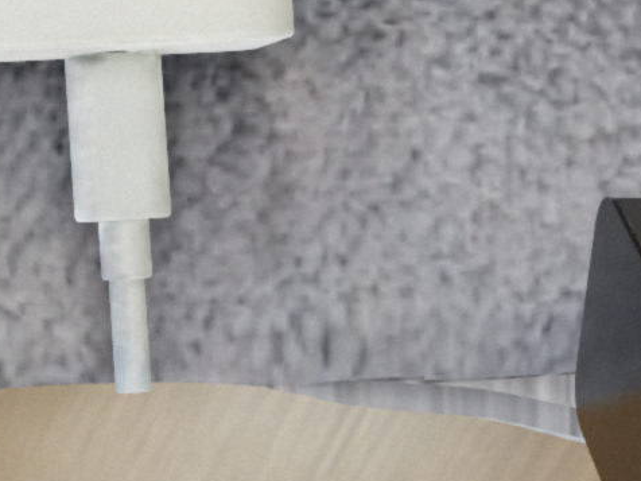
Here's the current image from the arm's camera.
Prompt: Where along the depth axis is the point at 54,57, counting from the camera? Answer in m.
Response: 0.197 m

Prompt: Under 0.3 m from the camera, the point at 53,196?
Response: yes

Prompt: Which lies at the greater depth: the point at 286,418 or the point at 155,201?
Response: the point at 286,418

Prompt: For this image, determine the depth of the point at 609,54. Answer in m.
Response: 0.212 m

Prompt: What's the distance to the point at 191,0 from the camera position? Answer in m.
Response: 0.185 m

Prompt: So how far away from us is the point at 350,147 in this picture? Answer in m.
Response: 0.212 m

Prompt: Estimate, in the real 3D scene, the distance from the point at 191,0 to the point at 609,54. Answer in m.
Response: 0.053 m

